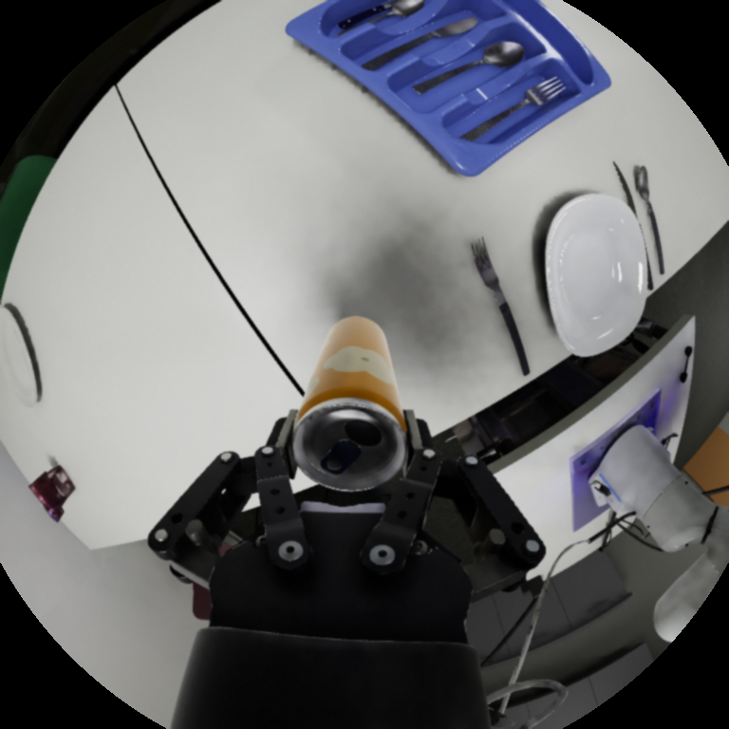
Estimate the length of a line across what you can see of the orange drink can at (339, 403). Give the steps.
Actual size: about 4.9 cm
Endpoints: (301, 403), (401, 403)
Size in the image = 401 - 301 = 100 px
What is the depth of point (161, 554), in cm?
6.3
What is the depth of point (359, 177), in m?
0.260
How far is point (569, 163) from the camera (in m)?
0.239
